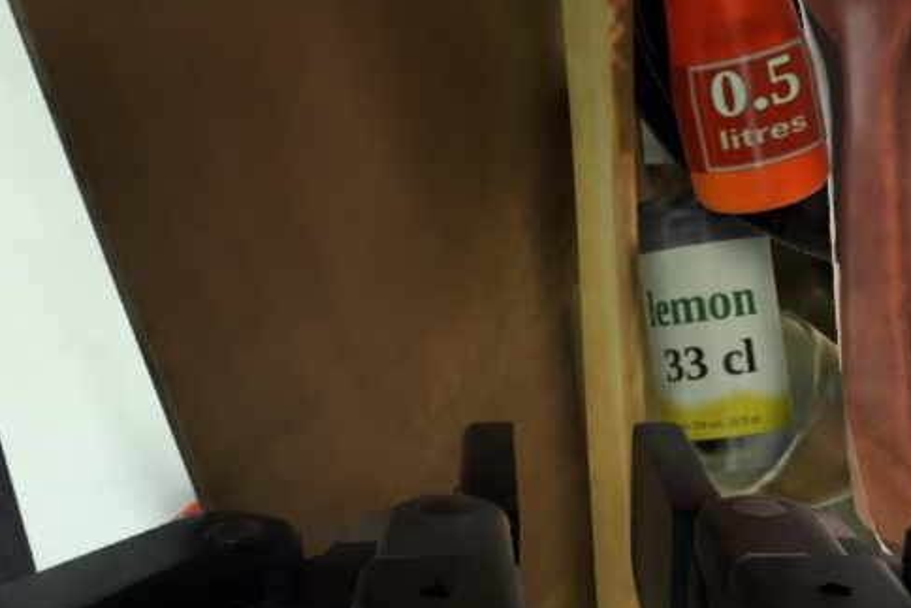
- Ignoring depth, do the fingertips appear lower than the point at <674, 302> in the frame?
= yes
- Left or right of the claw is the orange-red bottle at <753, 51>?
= right
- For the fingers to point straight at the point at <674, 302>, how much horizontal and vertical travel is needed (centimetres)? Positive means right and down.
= +2.5, -1.4
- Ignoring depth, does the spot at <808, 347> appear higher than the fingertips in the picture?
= yes
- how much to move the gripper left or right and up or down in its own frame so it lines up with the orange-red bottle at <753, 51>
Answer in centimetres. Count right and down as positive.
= +3.3, -6.3
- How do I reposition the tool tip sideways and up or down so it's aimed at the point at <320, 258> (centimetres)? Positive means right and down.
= -3.5, -3.2
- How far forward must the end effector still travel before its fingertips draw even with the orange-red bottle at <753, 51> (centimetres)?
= 5.5
